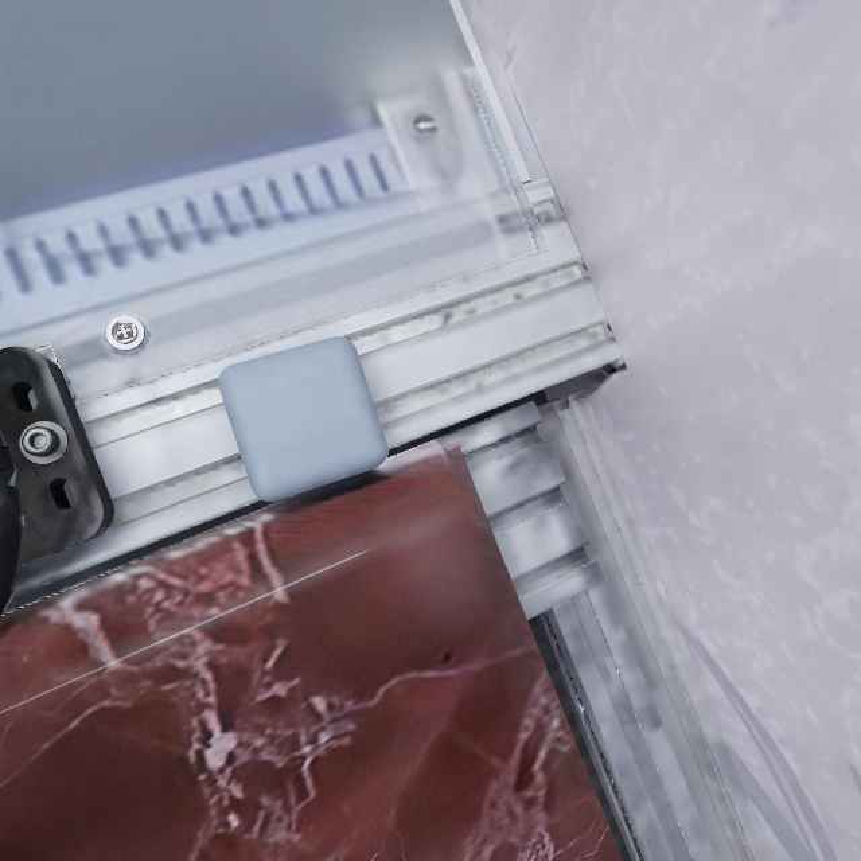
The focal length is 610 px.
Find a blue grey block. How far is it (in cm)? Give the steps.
Position in the image: (295, 441)
Opposite edges: (235, 438), (370, 394)
Span in the image = √((370 - 235)² + (438 - 394)²) = 142 px
Physical span ≈ 5.1 cm
Distance = focal length · physical span / span in the image = 610 · 5.1 / 142 = 21.9 cm
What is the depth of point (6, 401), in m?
0.205
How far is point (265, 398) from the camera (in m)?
0.217
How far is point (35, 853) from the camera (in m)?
0.211
